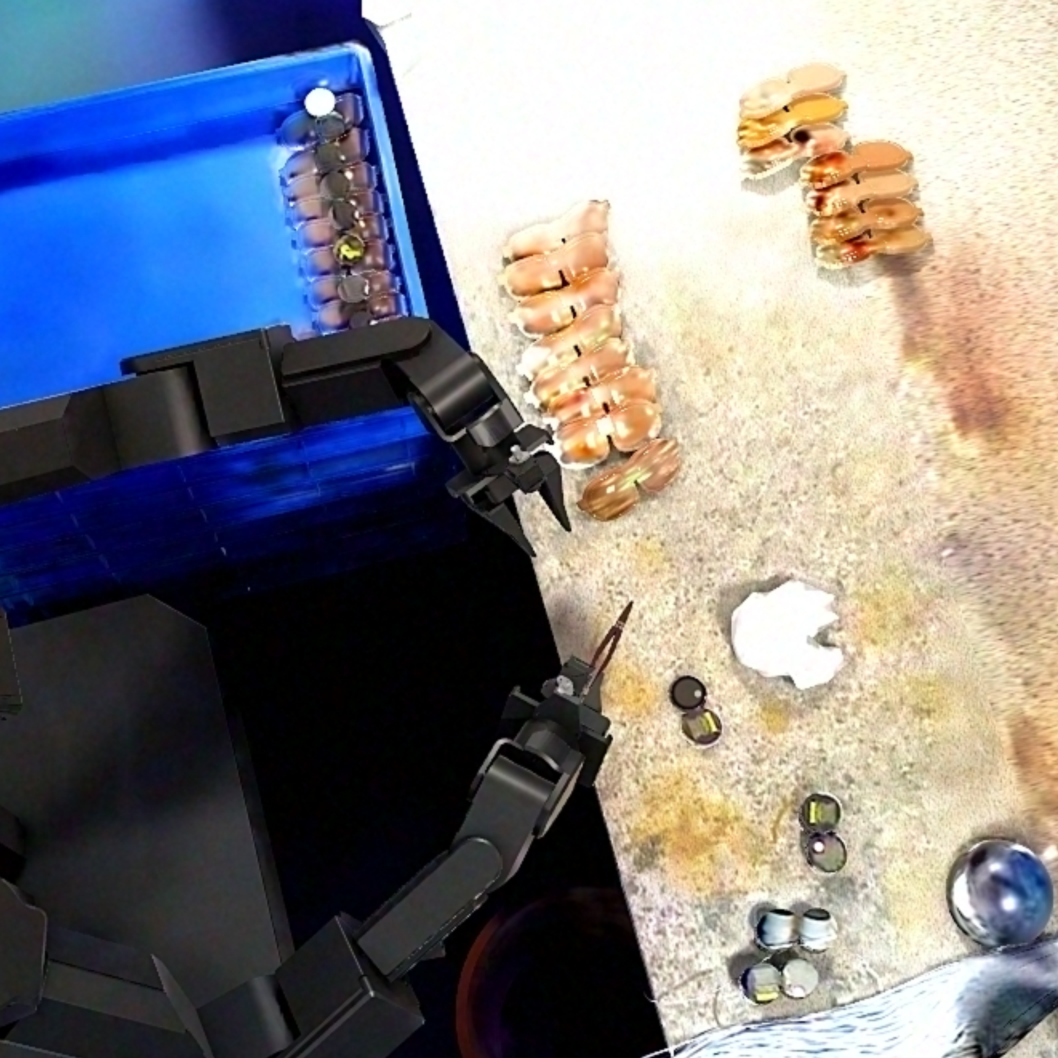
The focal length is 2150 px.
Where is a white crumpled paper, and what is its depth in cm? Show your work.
Location: (786, 615)
Edge pixels: (776, 589), (797, 687)
Span in the image = √((797 − 776)² + (687 − 589)²) = 100 px
Actual span ≈ 9.9 cm
Depth = focal length × actual span / span in the image = 2150 × 9.9 / 100 = 212.8 cm
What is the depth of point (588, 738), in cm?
194.0
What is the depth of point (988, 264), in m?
2.297
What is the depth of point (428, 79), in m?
2.380
